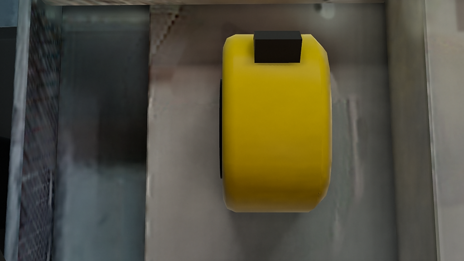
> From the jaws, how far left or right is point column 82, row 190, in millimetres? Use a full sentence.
Measured sideways from the fingers, the position of point column 82, row 190 is 76 mm left.
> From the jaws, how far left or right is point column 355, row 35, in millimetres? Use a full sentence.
Measured sideways from the fingers, the position of point column 355, row 35 is 40 mm right.
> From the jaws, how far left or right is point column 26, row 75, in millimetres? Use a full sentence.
Measured sideways from the fingers, the position of point column 26, row 75 is 89 mm left.
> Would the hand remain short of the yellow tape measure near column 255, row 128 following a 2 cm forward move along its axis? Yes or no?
Yes
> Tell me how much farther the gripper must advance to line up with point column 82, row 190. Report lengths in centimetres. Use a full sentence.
Depth-wise, along the approach, point column 82, row 190 lies in front of the fingers by 7.3 cm.
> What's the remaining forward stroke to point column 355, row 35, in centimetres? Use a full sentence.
Depth-wise, along the approach, point column 355, row 35 lies in front of the fingers by 10.8 cm.
